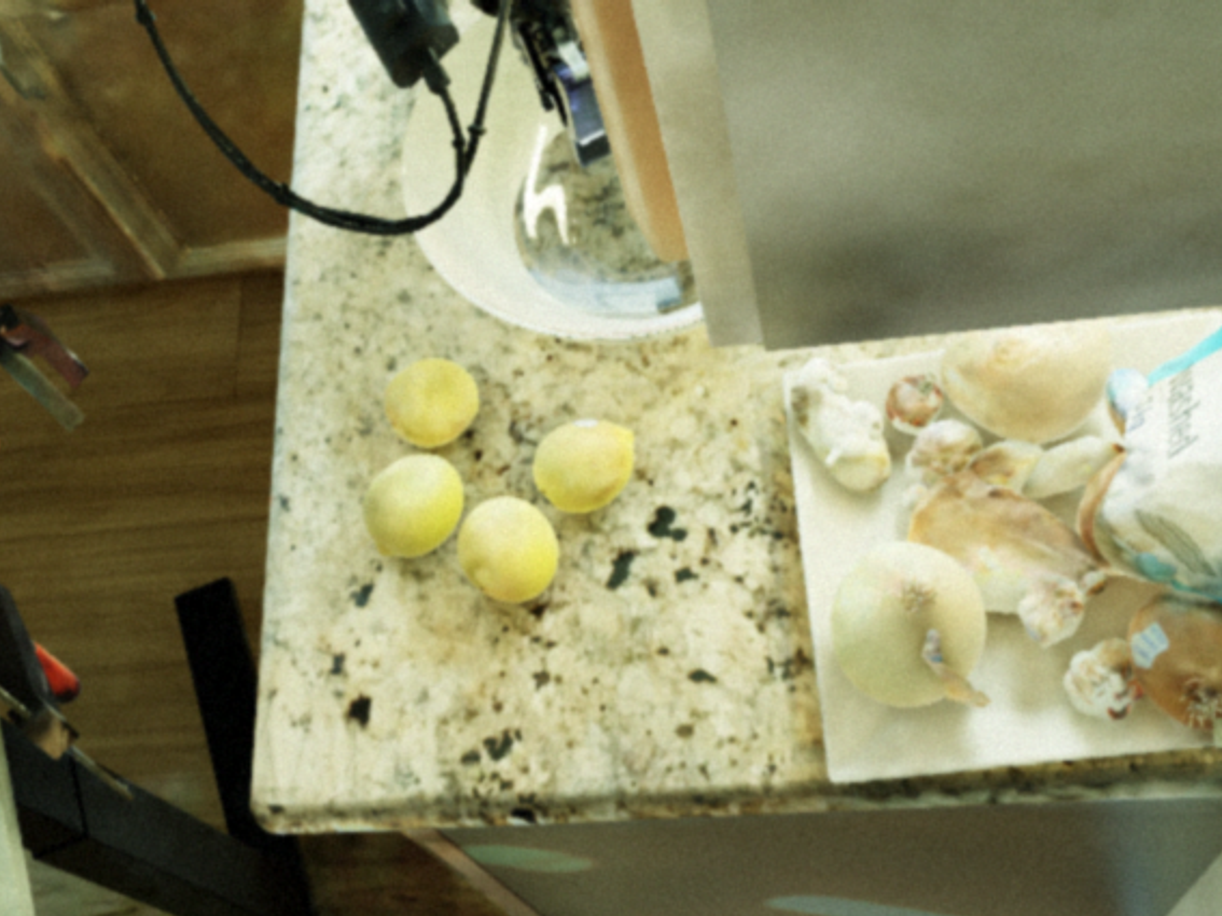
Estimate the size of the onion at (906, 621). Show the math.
True size ≈ 9.4 cm
Endpoints: (901, 541), (913, 706)
Size in pixels = sqrt((913 - 901)^2 + (706 - 541)^2) = 165 px
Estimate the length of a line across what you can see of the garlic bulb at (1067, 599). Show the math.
True size ≈ 5.2 cm
Endpoints: (1023, 622), (1107, 580)
Size in pixels = sqrt((1107 - 1023)^2 + (622 - 580)^2) = 94 px
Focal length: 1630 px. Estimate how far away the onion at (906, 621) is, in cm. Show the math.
Distance from the camera = focal length * true size / size in pixels = 1630 * 9.4 / 165 = 92.9 cm
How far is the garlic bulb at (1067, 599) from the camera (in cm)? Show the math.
Distance from the camera = focal length * true size / size in pixels = 1630 * 5.2 / 94 = 90.2 cm
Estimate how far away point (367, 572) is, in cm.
108.1
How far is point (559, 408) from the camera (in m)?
1.10
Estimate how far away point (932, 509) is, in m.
0.96
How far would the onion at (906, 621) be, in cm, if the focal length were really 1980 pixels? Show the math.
Distance from the camera = focal length * true size / size in pixels = 1980 * 9.4 / 165 = 112.8 cm
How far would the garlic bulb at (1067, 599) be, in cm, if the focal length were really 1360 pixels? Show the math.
Distance from the camera = focal length * true size / size in pixels = 1360 * 5.2 / 94 = 75.2 cm
